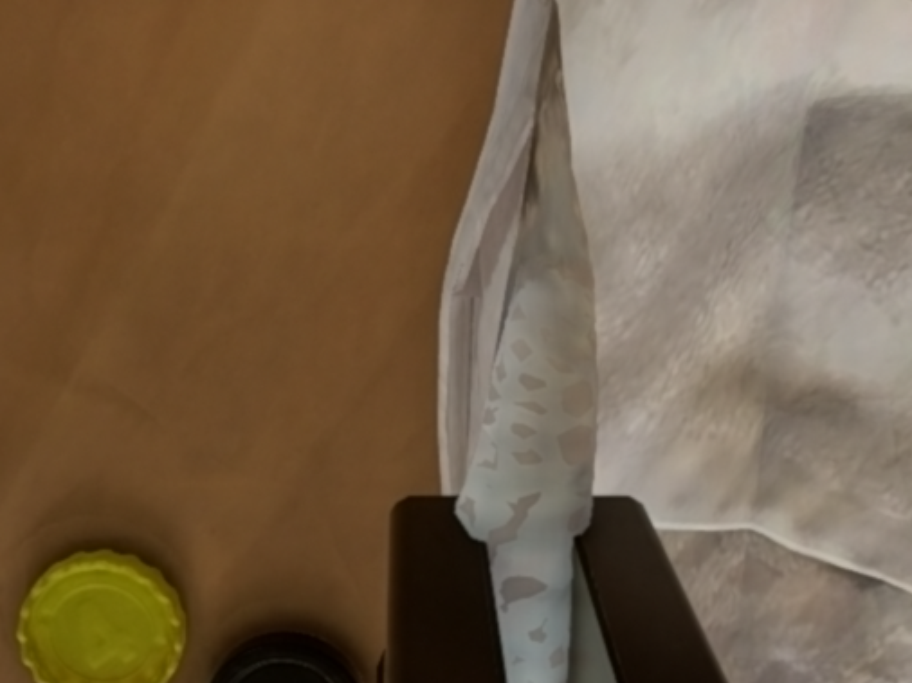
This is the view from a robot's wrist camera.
<question>How far forward of the tool tip is the yellow disc at (94, 646), along the tool axis in cm?</question>
<answer>12.4 centimeters</answer>
<question>how much to nudge the hand left or right for the yellow disc at (94, 646)
Use cm.</question>
<answer>Left 6.8 centimeters</answer>
<question>vertical gripper-frame offset to the yellow disc at (94, 646) in cm?</question>
<answer>Down 7.2 centimeters</answer>
